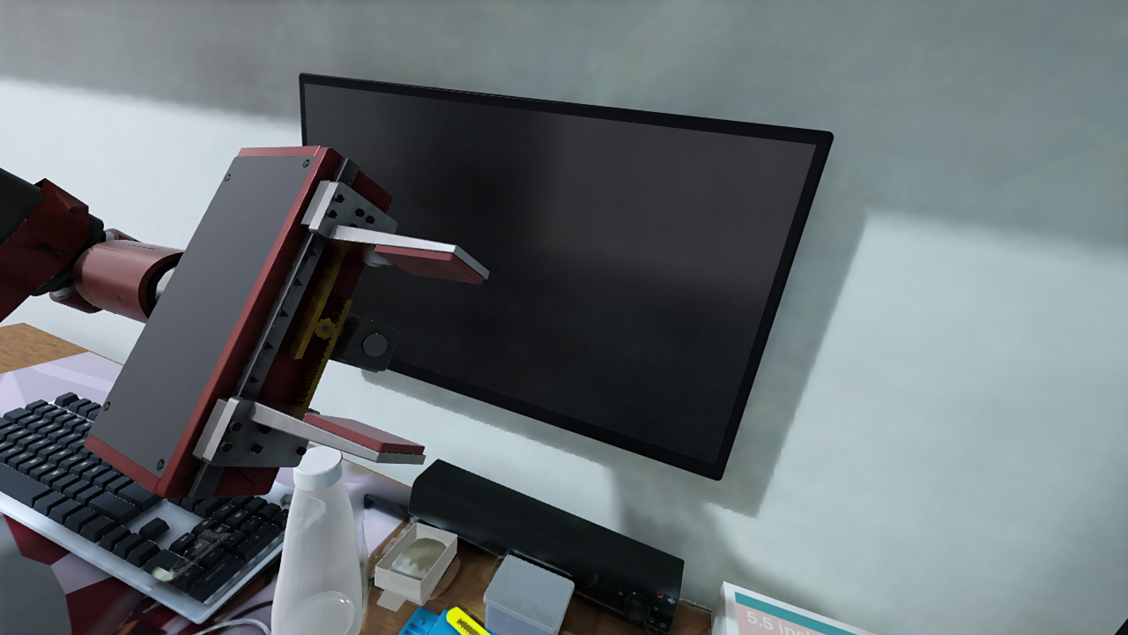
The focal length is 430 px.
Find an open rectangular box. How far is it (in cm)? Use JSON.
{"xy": [421, 569], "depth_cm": 41.8}
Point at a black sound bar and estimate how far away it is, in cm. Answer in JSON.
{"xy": [567, 551], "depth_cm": 42.7}
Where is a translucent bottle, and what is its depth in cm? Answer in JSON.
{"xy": [322, 521], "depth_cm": 31.6}
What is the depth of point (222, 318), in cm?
18.6
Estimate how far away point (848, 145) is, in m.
0.335
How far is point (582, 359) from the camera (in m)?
0.406
